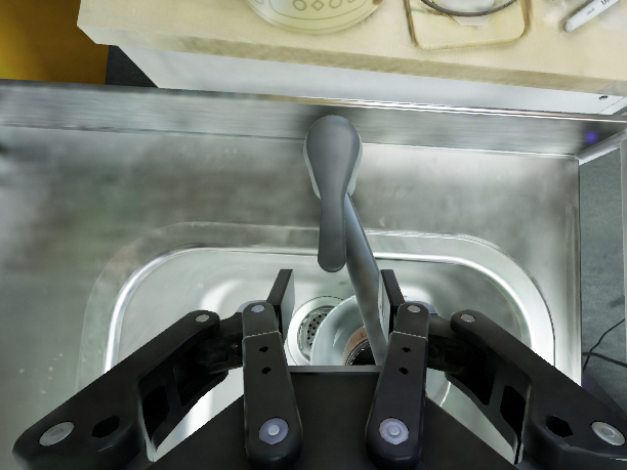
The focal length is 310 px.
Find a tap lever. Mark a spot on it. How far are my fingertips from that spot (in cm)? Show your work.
Where the fingertips would meet: pixel (336, 285), depth ≈ 16.5 cm
Tap lever: pixel (340, 154), depth ≈ 20.8 cm
Forward = object depth - fingertip depth = 20.8 - 16.5 = 4.3 cm
Right of the fingertips ≈ 0.2 cm
Down from the fingertips ≈ -8.3 cm
Total distance = sqrt(forward^2 + right^2 + down^2) = sqrt(4.3^2 + 0.2^2 + (-8.3)^2) = 9.3 cm
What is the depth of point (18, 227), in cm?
30.7
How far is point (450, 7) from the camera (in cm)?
31.3
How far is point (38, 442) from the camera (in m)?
0.07
